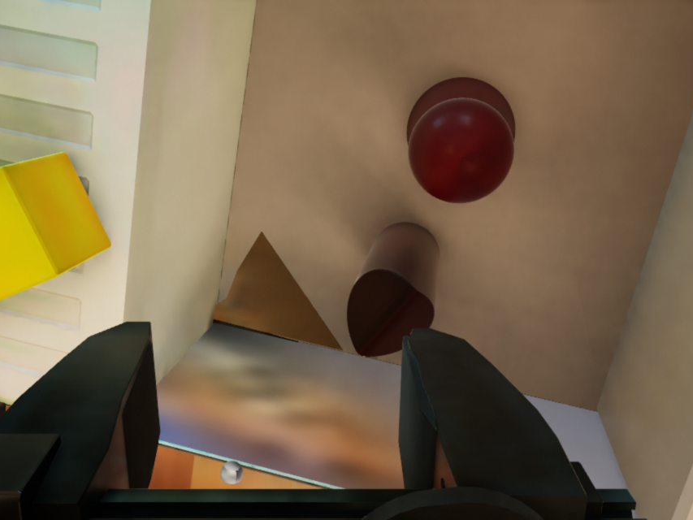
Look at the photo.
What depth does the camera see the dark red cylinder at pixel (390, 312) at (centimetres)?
I'd estimate 20.4cm.
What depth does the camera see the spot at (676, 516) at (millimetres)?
It's roughly 192mm from the lens.
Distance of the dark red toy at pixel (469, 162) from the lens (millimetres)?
Roughly 192mm.
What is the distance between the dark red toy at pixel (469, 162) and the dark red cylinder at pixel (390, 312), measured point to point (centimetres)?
About 4.9cm, straight-line.
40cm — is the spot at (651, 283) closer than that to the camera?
Yes.
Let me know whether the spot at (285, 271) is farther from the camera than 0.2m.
Yes.
